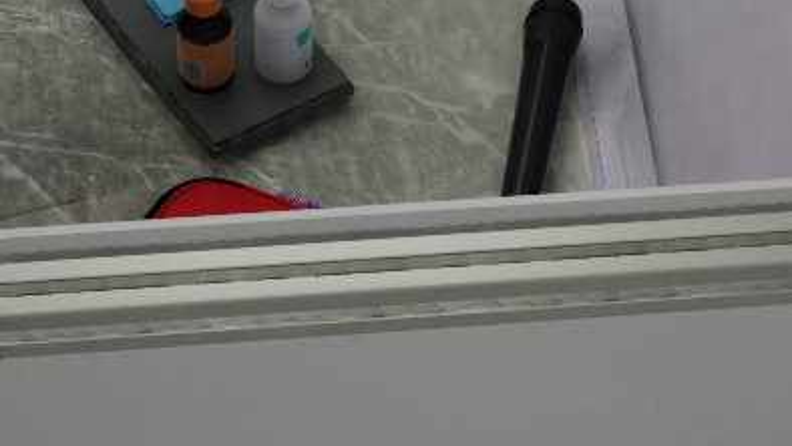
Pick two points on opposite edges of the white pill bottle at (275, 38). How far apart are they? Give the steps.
Real span ≈ 4.3 cm
Edge pixels: (255, 38), (311, 38)
Span in the image = 311 - 255 = 56 px
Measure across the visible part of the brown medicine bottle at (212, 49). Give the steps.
Real span ≈ 4.1 cm
Edge pixels: (179, 52), (233, 48)
Span in the image = √((233 - 179)² + (52 - 48)²) = 54 px
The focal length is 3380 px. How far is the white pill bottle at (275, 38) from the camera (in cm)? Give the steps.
Distance from the camera = focal length × real span / span in the image = 3380 × 4.3 / 56 = 259.5 cm
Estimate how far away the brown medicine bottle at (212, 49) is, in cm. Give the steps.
Distance from the camera = focal length × real span / span in the image = 3380 × 4.1 / 54 = 256.6 cm
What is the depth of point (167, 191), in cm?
248.2
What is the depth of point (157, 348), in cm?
152.9
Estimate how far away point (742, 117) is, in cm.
215.8
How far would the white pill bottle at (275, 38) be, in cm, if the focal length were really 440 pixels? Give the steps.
Distance from the camera = focal length × real span / span in the image = 440 × 4.3 / 56 = 33.8 cm
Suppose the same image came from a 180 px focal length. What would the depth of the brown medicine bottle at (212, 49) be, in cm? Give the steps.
Distance from the camera = focal length × real span / span in the image = 180 × 4.1 / 54 = 13.7 cm
